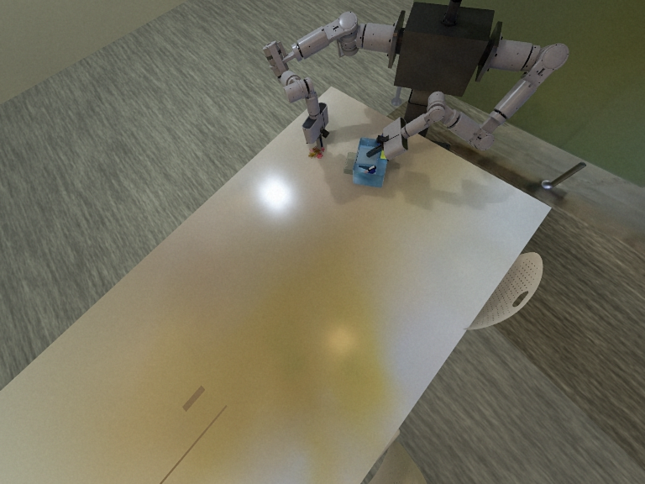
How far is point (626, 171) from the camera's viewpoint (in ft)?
5.424

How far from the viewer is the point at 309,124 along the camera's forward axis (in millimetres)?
1113

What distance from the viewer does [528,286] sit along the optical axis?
995 millimetres

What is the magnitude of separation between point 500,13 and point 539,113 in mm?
667

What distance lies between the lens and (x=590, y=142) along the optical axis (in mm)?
1666

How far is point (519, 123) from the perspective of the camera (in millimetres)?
1875

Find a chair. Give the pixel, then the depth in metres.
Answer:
[537, 260], 1.023 metres

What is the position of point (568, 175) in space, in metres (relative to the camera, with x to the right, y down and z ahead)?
(1.738, -0.471, 1.852)

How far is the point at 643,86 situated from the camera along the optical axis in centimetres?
133.1

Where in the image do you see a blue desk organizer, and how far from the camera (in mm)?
(361, 160), 1214 mm

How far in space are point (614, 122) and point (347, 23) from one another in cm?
165.4

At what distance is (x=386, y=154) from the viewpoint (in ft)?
3.585

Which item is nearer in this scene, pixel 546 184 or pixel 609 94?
pixel 609 94

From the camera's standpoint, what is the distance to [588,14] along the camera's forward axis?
50.32 inches

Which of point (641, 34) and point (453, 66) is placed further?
point (641, 34)

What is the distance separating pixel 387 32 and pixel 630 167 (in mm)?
1774

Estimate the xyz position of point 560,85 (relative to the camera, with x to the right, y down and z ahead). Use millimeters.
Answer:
(1409, -927, 1554)

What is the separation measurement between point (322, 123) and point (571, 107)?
5.270 feet
